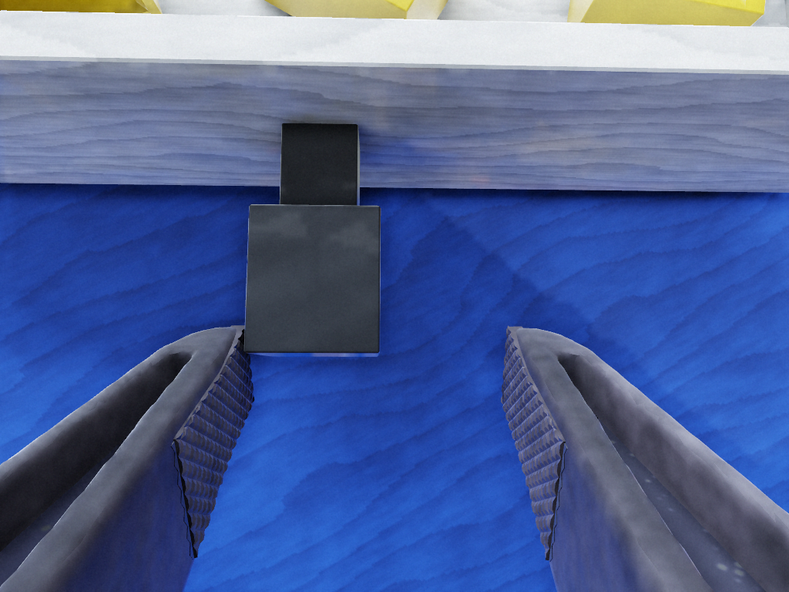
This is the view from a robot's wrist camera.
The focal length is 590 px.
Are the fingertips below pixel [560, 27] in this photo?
Yes.
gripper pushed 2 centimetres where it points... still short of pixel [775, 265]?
Yes.
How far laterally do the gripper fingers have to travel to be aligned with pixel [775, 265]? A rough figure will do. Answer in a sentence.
It comes to 8 centimetres to the right.
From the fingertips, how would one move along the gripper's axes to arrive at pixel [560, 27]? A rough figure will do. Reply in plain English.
2 centimetres to the right, 4 centimetres up and 1 centimetre forward in the hand's frame.
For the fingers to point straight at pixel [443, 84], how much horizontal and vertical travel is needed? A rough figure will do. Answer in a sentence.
You'd go 1 centimetre to the right and 3 centimetres up.
